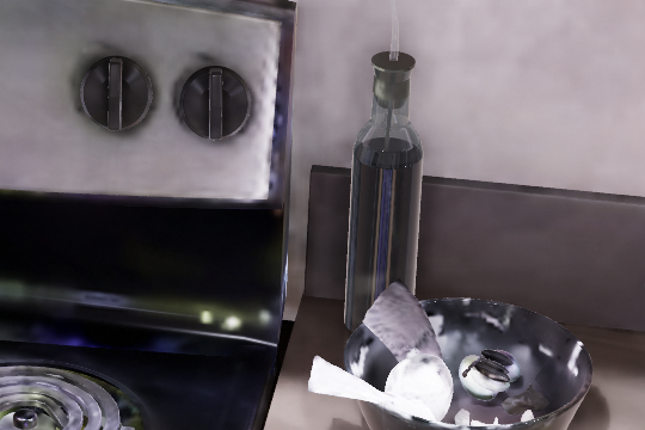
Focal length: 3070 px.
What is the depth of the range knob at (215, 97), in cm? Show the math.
Real size ~ 5.4 cm
Edge pixels: (215, 65), (215, 139)
Size in pixels = 139 - 65 = 74 px
Depth = focal length * real size / size in pixels = 3070 * 5.4 / 74 = 224.0 cm
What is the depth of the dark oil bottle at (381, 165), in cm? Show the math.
Real size ~ 5.1 cm
Edge pixels: (352, 164), (422, 168)
Size in pixels = sqrt((422 - 352)**2 + (168 - 164)**2) = 70 px
Depth = focal length * real size / size in pixels = 3070 * 5.1 / 70 = 223.7 cm
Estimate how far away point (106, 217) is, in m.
2.262
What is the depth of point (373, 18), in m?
2.243
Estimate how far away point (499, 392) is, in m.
2.220
